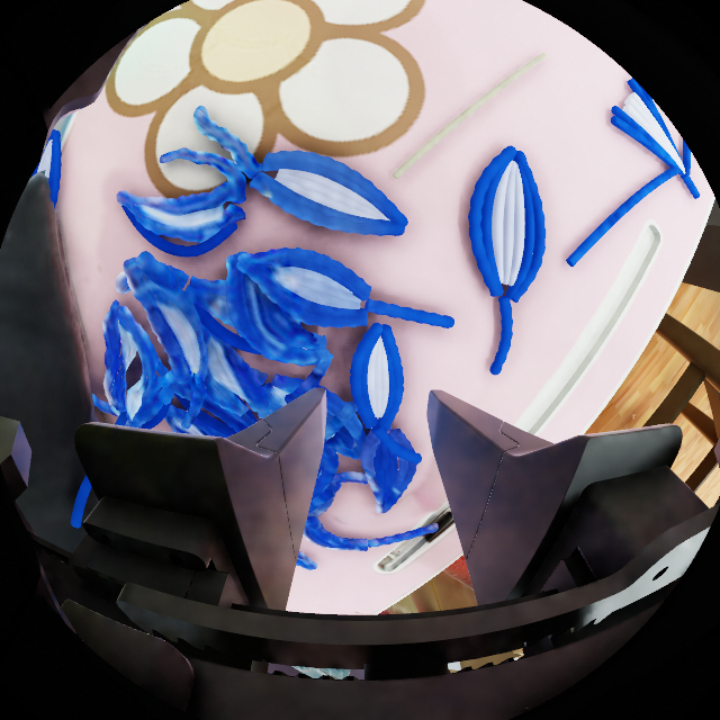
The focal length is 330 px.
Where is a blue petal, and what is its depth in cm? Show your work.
Location: (381, 395)
Edge pixels: (353, 402), (403, 392)
Size in the image = √((403 - 353)² + (402 - 392)²) = 51 px
Physical size ≈ 2.4 cm
Distance from the camera = focal length · physical size / size in the image = 330 · 2.4 / 51 = 15.5 cm
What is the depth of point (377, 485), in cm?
16.9
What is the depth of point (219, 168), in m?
0.123
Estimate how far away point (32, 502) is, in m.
0.092
